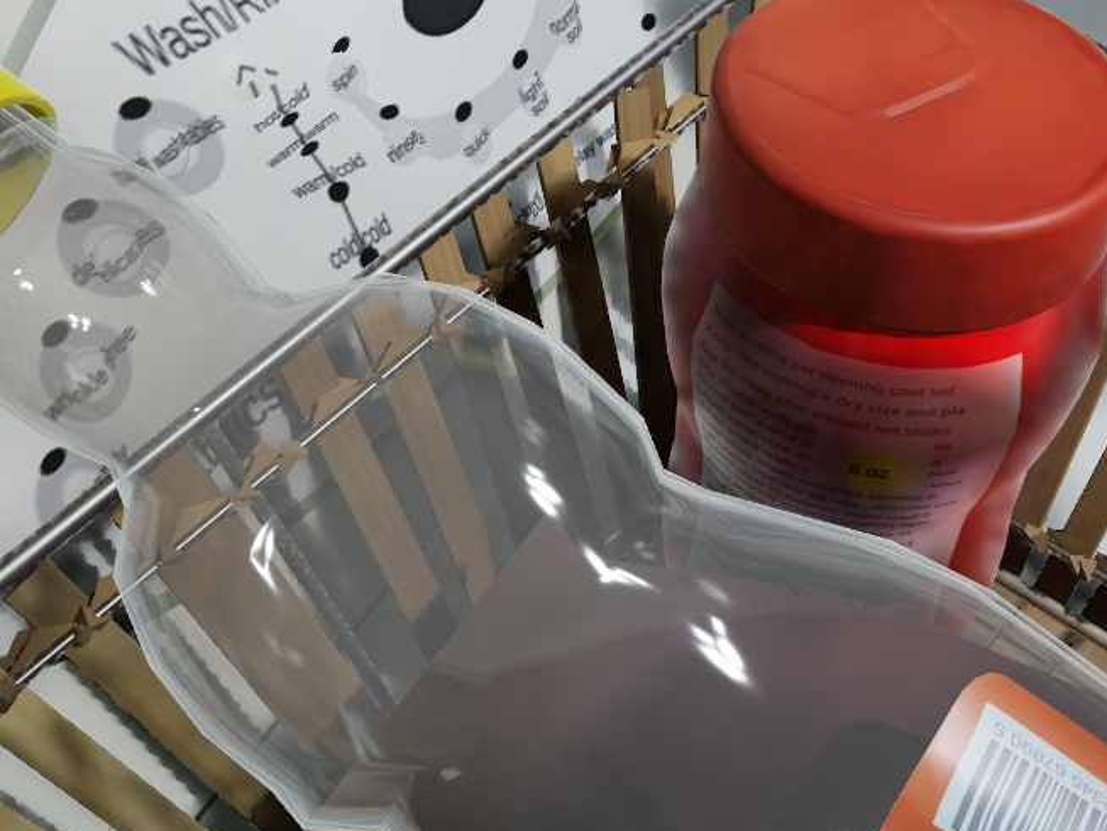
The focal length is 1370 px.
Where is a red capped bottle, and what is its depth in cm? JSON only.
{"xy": [811, 256], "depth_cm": 18.7}
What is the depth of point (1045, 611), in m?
0.30
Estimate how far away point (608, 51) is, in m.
0.36
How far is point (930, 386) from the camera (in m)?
0.20
